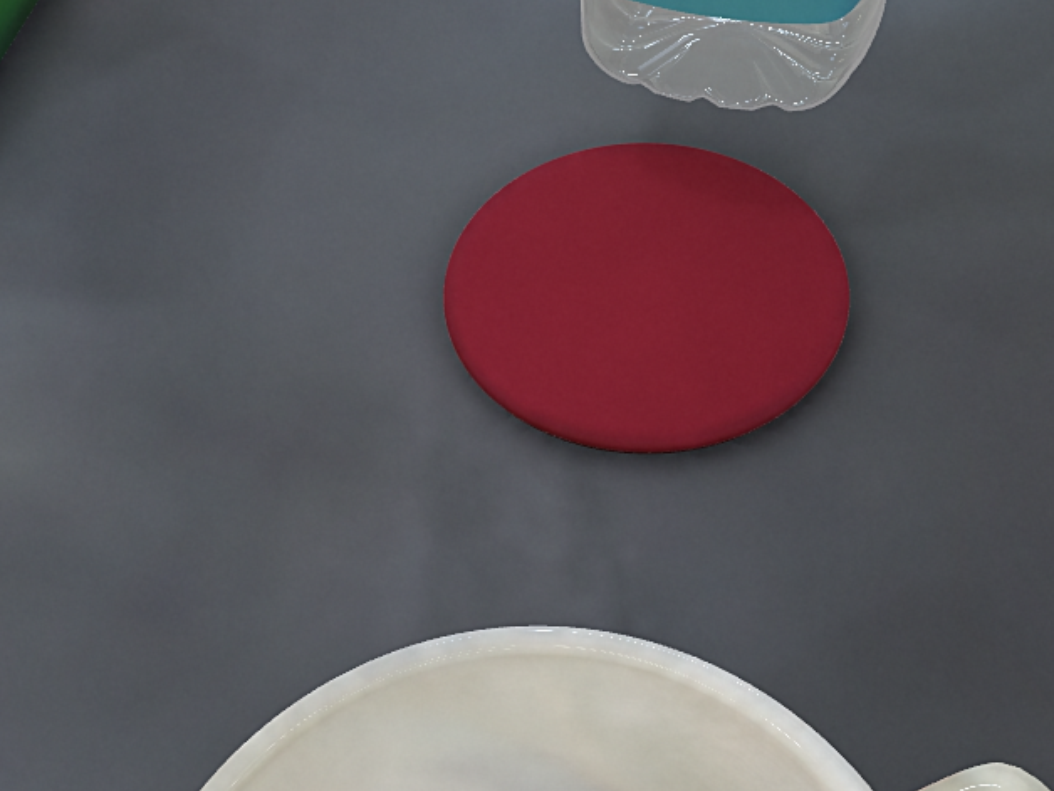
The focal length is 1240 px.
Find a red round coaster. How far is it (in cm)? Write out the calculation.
Location: (546, 281)
Opposite edges: (443, 298), (849, 298)
Size in pixels = 849 - 443 = 406 px
Actual size ≈ 8.7 cm
Distance from the camera = focal length × actual size / size in pixels = 1240 × 8.7 / 406 = 26.6 cm
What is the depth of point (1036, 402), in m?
0.252
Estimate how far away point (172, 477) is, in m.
0.254
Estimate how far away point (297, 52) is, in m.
0.325
